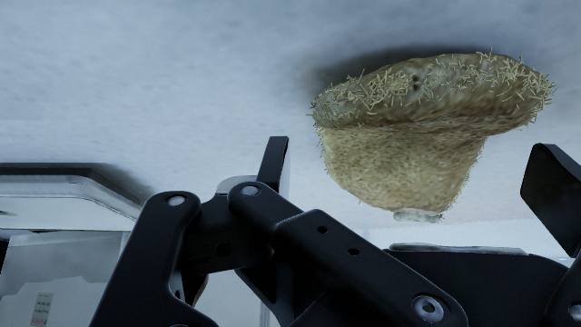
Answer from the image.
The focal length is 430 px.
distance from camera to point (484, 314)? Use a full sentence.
Looking through the camera, point (484, 314) is about 7.9 cm away.

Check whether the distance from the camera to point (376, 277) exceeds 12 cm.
No

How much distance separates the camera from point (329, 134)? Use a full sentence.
From where the picture was taken, point (329, 134) is about 18.4 cm away.

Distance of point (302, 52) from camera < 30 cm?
Yes

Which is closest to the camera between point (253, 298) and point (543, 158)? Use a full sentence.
Between point (253, 298) and point (543, 158), the lens is nearest to point (543, 158).

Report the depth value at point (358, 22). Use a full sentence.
The distance between the camera and point (358, 22) comes out to 12.7 cm.

